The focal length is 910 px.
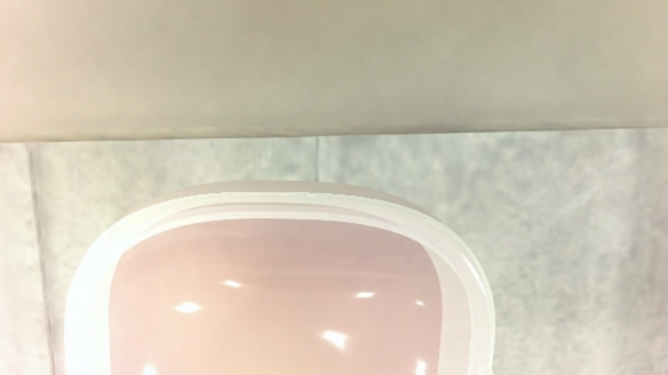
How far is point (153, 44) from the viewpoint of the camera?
18.4cm

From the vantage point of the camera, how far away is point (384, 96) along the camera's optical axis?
18.5 centimetres

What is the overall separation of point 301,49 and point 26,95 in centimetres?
5.6

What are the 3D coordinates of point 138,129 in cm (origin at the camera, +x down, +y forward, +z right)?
(-1.1, 18.1, -3.9)

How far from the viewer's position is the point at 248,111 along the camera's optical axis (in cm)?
18.3

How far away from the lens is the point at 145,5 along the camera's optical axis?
185mm

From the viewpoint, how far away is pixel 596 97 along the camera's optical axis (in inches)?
7.35

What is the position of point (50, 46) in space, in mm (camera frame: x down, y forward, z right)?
(-28, 183, -57)

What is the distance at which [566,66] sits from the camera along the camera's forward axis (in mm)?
188

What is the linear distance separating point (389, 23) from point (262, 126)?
0.111 feet

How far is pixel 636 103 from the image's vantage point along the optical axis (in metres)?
0.187

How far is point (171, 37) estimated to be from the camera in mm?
184

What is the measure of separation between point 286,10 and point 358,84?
21mm

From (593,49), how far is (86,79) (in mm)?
103

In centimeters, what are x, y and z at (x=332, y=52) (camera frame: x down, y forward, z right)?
(-2.8, 18.6, 0.0)

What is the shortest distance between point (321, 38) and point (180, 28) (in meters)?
0.029

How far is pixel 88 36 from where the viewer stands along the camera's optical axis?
18.4 cm
